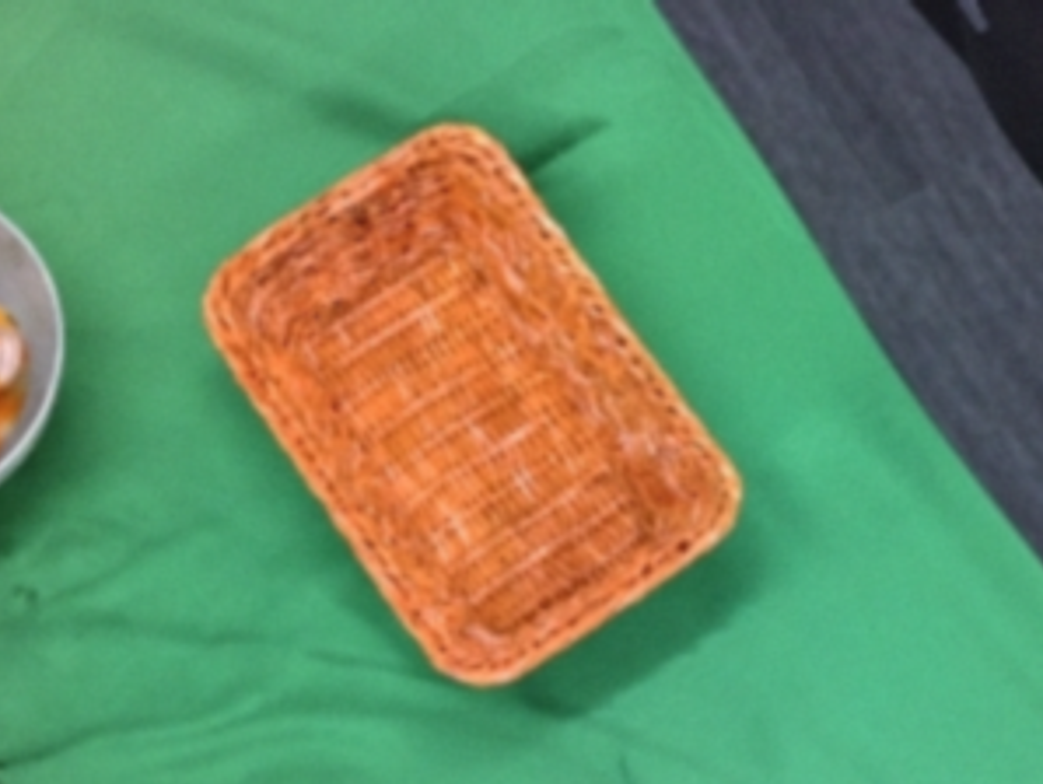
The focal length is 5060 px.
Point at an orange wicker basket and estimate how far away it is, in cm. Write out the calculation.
Location: (400, 428)
Endpoints: (322, 192), (616, 612)
Size in pixels = √((616 - 322)² + (612 - 192)²) = 513 px
Real size ≈ 29.8 cm
Depth = focal length × real size / size in pixels = 5060 × 29.8 / 513 = 293.9 cm
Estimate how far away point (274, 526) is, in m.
2.921
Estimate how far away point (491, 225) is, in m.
2.914
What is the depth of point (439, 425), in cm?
292.3
